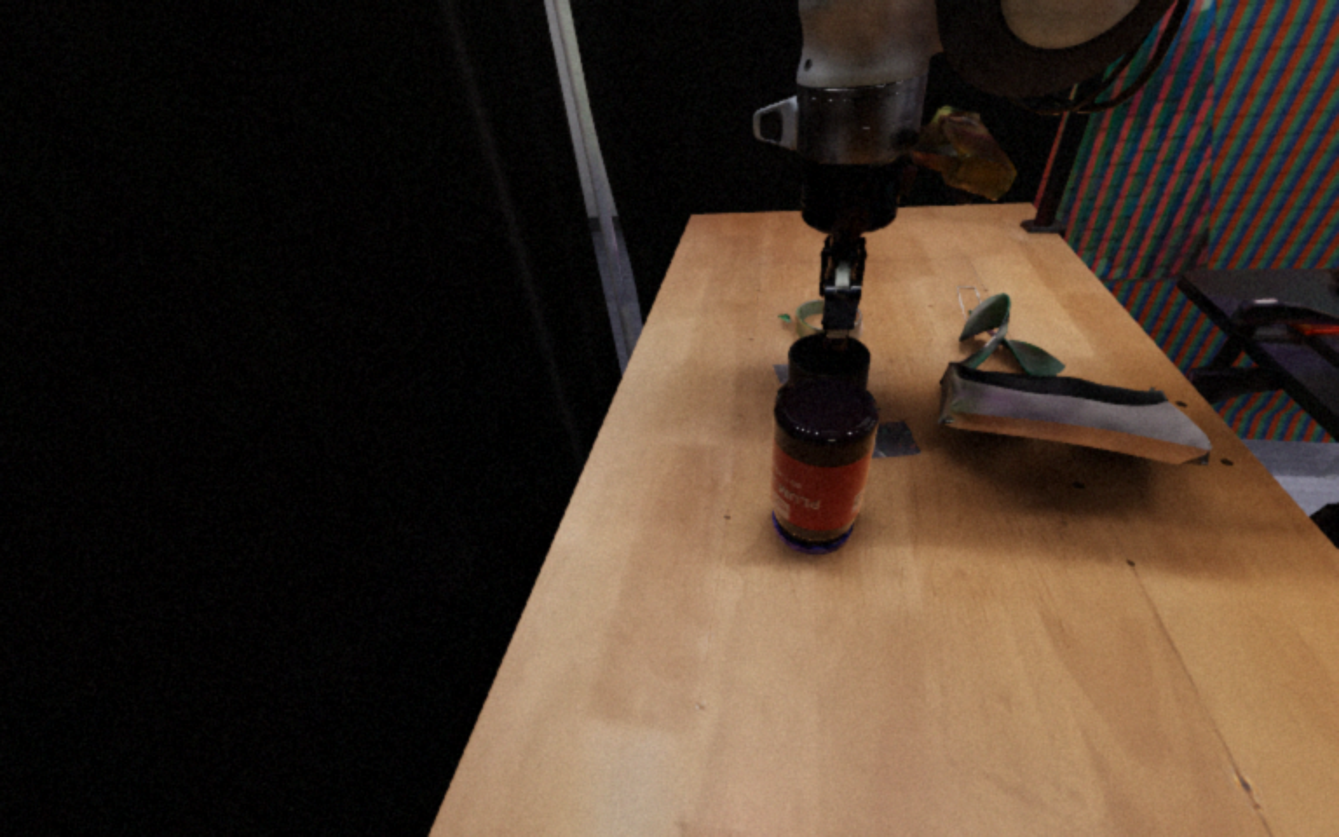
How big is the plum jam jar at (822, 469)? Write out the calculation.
True size ≈ 13.6 cm
Edges: (819, 547), (827, 378)
Apparent size = sqrt((827 - 819)^2 + (547 - 378)^2) = 169 px
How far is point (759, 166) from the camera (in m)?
1.027
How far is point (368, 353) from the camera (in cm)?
55.0
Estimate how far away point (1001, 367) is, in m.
0.595
